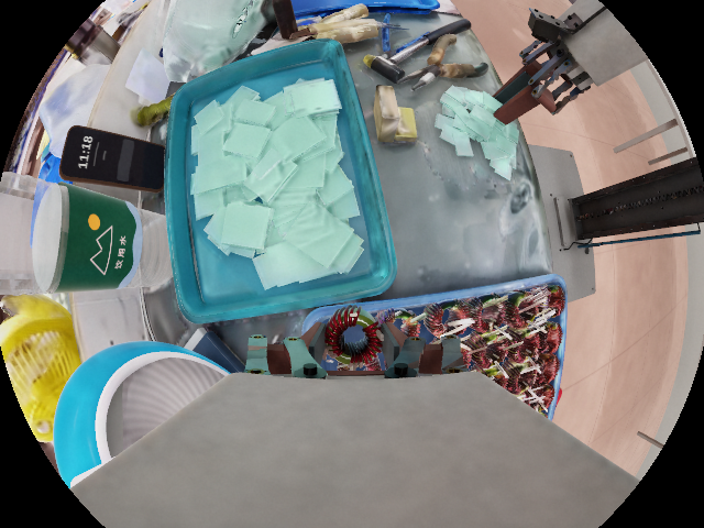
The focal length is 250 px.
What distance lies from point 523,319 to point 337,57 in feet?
1.27

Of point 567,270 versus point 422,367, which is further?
point 567,270

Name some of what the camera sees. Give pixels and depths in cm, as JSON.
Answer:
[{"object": "pale green square sheet", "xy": [316, 101], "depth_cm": 24.6}, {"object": "black phone", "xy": [105, 167], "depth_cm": 18.4}, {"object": "teal tray", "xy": [212, 273], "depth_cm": 26.7}, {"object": "red toroid coil", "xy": [341, 323], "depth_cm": 16.9}, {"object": "small yellow block", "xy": [403, 120], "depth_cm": 26.4}]

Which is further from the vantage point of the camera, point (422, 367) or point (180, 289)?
point (180, 289)

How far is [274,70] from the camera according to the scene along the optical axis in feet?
0.85

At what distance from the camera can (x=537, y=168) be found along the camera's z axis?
0.63 meters

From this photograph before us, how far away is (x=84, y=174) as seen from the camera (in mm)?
157

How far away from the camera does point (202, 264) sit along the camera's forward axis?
0.876 feet

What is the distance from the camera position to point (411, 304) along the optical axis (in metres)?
0.24

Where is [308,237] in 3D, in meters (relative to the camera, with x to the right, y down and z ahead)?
(-0.045, -0.028, 0.257)

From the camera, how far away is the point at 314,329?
15.7 cm

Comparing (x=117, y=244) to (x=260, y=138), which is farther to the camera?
(x=260, y=138)

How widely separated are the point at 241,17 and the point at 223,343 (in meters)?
0.45

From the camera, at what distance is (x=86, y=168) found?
0.16 m

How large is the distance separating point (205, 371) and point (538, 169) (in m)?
0.98

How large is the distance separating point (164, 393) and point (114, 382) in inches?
1.81

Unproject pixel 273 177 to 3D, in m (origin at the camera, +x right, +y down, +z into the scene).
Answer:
(-0.085, -0.094, 0.250)

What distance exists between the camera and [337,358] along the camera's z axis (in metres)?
0.17
